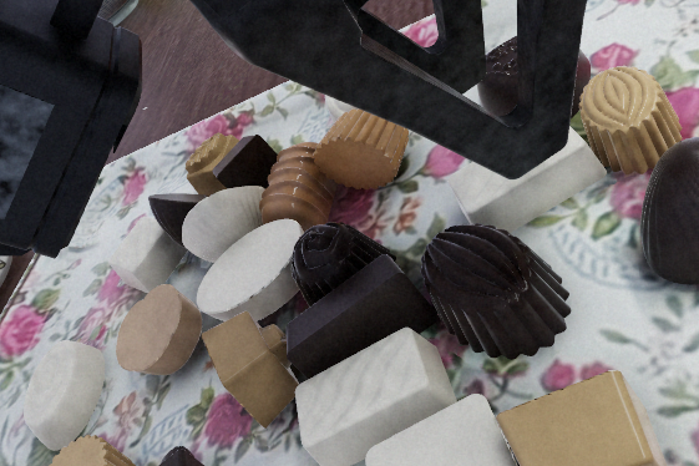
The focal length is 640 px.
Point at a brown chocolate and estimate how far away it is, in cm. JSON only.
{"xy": [258, 363], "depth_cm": 15.8}
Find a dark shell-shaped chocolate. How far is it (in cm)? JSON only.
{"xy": [690, 228], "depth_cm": 12.1}
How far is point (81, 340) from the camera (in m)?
0.25
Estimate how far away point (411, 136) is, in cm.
21.3
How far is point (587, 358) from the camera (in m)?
0.13
